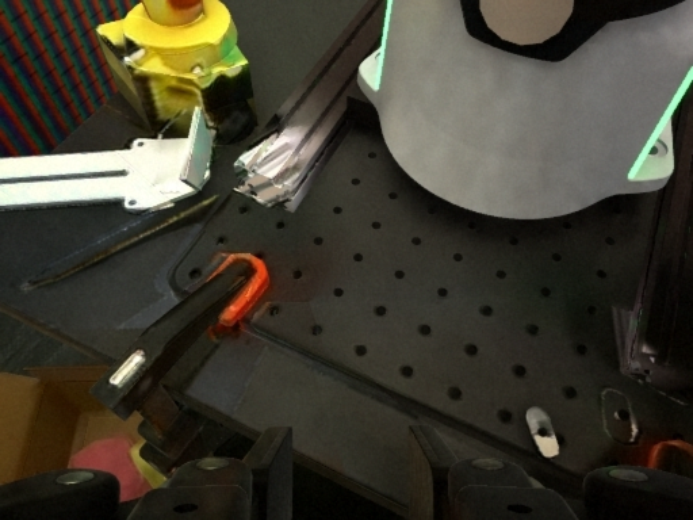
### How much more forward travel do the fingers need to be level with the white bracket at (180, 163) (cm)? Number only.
22

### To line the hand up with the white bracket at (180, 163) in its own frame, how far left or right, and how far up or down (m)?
left 0.11, up 0.13

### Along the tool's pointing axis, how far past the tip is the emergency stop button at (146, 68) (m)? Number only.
0.19

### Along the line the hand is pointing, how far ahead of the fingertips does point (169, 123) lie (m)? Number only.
0.22

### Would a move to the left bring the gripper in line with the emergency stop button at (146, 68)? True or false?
True.

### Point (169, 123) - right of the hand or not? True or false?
False.

